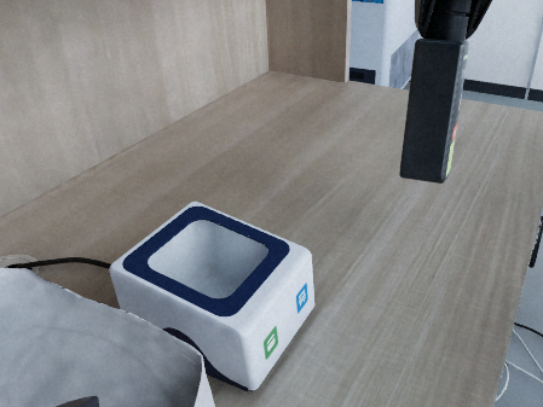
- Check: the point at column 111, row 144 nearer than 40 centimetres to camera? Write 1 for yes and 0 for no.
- 0
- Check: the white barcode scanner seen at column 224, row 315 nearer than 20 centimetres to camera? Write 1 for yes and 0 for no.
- 0
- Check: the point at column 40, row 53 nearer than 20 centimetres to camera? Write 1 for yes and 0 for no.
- 0
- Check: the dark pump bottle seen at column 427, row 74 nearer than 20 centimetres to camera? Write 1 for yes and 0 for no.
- 0
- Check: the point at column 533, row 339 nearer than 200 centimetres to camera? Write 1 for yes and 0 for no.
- 1
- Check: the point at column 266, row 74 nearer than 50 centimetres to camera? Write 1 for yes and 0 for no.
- 0
